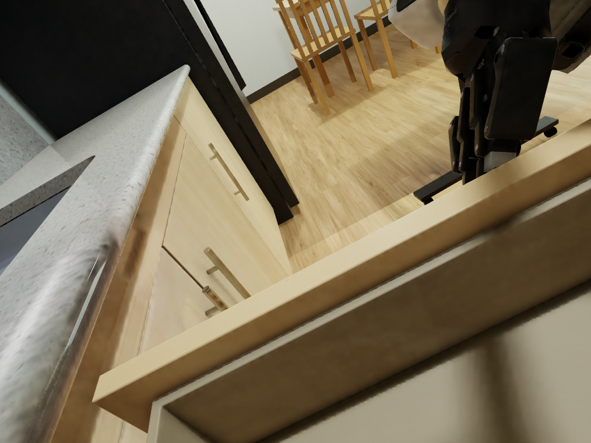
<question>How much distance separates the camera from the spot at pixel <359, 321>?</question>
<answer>The camera is 20.5 cm from the spot at pixel <359, 321>.</answer>
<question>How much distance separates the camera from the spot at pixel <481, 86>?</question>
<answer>The camera is 25.1 cm from the spot at pixel <481, 86>.</answer>
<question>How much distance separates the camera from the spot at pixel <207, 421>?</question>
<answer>The camera is 22.6 cm from the spot at pixel <207, 421>.</answer>
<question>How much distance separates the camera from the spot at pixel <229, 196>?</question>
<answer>The camera is 98.2 cm from the spot at pixel <229, 196>.</answer>
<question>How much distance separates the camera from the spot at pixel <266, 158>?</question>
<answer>The camera is 163.3 cm from the spot at pixel <266, 158>.</answer>
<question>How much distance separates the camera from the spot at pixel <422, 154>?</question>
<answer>The camera is 175.2 cm from the spot at pixel <422, 154>.</answer>
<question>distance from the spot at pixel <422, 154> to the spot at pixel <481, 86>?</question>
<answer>Just about 160.3 cm.</answer>
